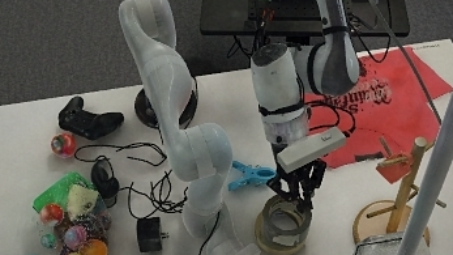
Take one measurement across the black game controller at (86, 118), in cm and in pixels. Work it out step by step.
Physical size ~ 14.3 cm
Endpoints: (62, 109), (114, 130)
Size in the image = sqrt((114 - 62)**2 + (130 - 109)**2) = 56 px
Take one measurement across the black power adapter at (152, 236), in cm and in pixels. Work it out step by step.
Physical size ~ 7.3 cm
Endpoints: (150, 217), (154, 250)
Size in the image = sqrt((154 - 150)**2 + (250 - 217)**2) = 33 px
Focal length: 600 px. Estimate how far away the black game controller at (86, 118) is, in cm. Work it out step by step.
Depth = focal length * physical size / size in the image = 600 * 14.3 / 56 = 153.2 cm
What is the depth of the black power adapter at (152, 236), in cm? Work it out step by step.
Depth = focal length * physical size / size in the image = 600 * 7.3 / 33 = 132.7 cm
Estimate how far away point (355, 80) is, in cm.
114.5
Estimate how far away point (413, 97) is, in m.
1.53
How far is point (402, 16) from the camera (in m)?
1.73
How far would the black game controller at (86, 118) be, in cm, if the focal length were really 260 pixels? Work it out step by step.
Depth = focal length * physical size / size in the image = 260 * 14.3 / 56 = 66.4 cm
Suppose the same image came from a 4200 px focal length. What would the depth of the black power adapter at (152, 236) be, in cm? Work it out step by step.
Depth = focal length * physical size / size in the image = 4200 * 7.3 / 33 = 929.1 cm
